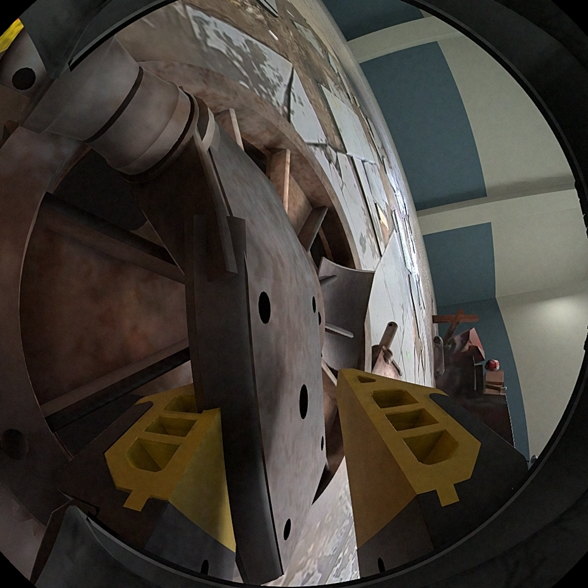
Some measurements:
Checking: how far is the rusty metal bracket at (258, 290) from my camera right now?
7.8 cm
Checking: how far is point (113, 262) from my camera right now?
8.8 cm
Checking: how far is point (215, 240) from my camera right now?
6.5 cm
